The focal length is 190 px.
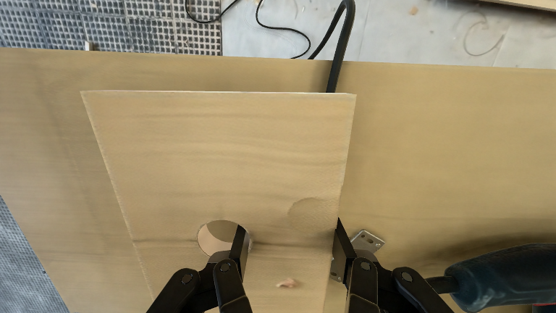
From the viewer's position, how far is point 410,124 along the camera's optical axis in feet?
0.540

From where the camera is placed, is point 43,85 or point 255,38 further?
point 255,38

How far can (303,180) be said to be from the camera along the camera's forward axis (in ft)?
0.379

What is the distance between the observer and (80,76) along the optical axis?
15.5 centimetres

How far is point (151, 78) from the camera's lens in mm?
154

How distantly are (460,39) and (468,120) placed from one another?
3.515ft

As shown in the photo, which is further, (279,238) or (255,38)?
(255,38)

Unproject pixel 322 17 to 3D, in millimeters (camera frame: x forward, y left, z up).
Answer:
(815, -193, 605)

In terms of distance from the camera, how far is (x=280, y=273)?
144 mm

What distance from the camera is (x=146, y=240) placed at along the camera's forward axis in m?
0.132

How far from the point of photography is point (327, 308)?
26.0cm

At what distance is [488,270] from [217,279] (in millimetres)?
248

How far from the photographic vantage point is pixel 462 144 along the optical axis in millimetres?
171

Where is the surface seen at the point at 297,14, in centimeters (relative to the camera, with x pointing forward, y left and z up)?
(81.1, -8.3, 61.5)

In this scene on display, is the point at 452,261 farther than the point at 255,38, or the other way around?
the point at 255,38

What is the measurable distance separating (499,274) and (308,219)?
200mm

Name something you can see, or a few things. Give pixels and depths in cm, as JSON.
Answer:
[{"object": "black drill cord", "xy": [335, 65], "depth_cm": 14.1}]
